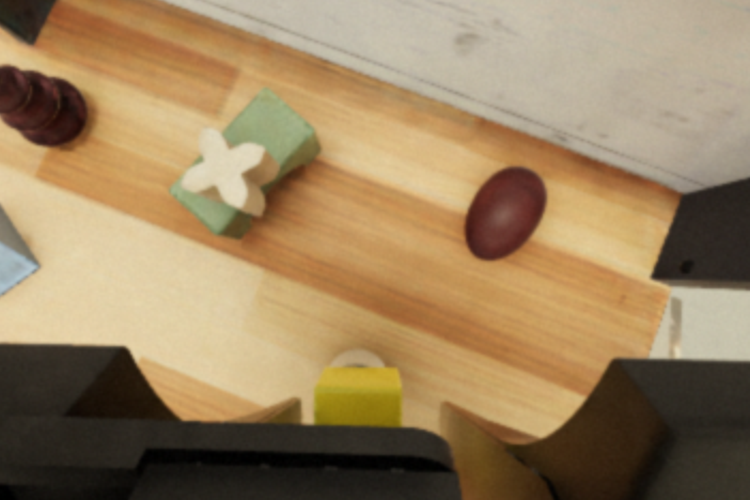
The estimate for the length of the dark red egg near (498, 229) is 0.05 metres.
From the image, the width of the dark red egg near (498, 229) is estimated at 0.03 metres.
The real-world distance between the dark red egg near (498, 229) and the dark red tiered tree near (50, 116) is approximately 0.21 metres.
